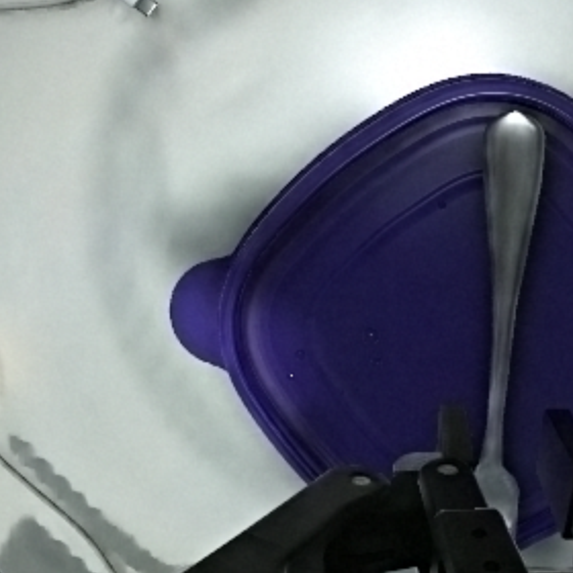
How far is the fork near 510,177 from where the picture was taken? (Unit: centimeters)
Roughly 18.4 centimeters.
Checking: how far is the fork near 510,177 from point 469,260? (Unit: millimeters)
33 millimeters or so.
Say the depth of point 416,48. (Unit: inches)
I'd say 7.5 inches.
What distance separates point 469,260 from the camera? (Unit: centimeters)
The camera is 19.8 centimeters from point 469,260.
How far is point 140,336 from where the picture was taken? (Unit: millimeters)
The camera is 233 millimeters from point 140,336.
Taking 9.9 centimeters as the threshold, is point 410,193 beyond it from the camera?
yes
